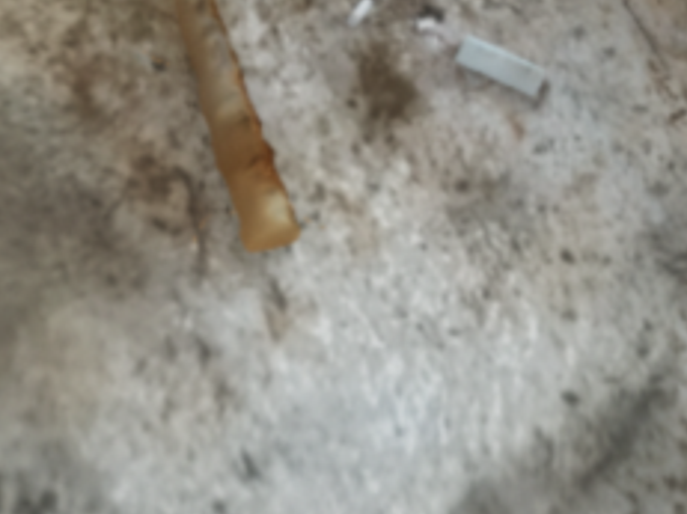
Input: Say the depth of the surface at (260,161).
Output: Around 1.94 m.
Input: Less than 1.1 m between the lens and the surface at (245,185)?
Output: No
Input: what's the real distance the small pale grey block at pixel (498,63) to the brown stick at pixel (200,19)
Output: That's roughly 0.20 m.
Input: If I'm looking through this camera, how far away is the small pale grey block at pixel (498,63)?
Output: Its depth is about 2.07 m.
Input: The surface at (245,185) is how far from the surface at (504,63)?
Output: Looks like 0.22 m.
Input: How far is the brown stick at pixel (200,19) from me, looking through this camera?
Output: The depth is 1.98 m.
